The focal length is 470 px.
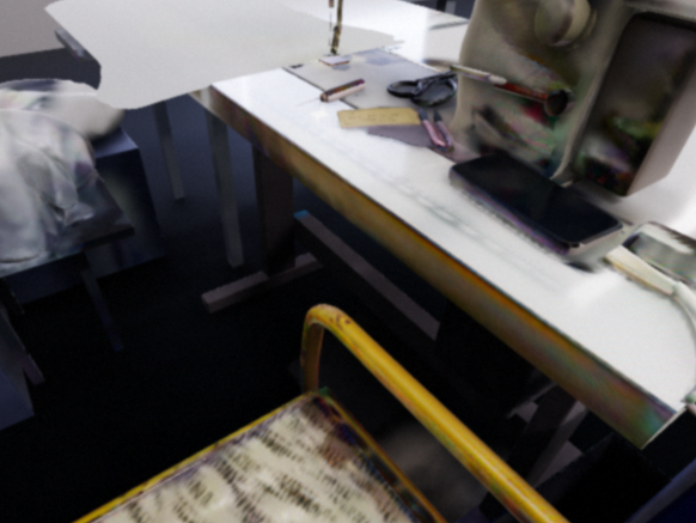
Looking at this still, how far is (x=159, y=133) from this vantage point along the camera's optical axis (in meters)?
1.661

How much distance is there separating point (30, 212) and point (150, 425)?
1.717 feet

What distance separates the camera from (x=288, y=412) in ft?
1.623

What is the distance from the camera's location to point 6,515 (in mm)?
839

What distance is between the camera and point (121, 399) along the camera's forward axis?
1.074 metres

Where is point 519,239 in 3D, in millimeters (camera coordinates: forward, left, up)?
(382, -132, 14)

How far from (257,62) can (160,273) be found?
3.106 ft

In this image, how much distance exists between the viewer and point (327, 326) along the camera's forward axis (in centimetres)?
42.8

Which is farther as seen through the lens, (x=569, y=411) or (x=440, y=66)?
(x=440, y=66)

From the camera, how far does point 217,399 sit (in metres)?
1.094

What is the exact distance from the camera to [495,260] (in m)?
0.359

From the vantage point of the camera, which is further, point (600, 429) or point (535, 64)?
point (600, 429)

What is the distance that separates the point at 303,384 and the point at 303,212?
0.874m

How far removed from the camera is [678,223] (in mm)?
413

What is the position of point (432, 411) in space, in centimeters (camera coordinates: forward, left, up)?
(35.1, -6.3, -11.6)

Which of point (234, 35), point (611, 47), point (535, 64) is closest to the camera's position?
point (611, 47)

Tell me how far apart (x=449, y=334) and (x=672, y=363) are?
0.338 meters
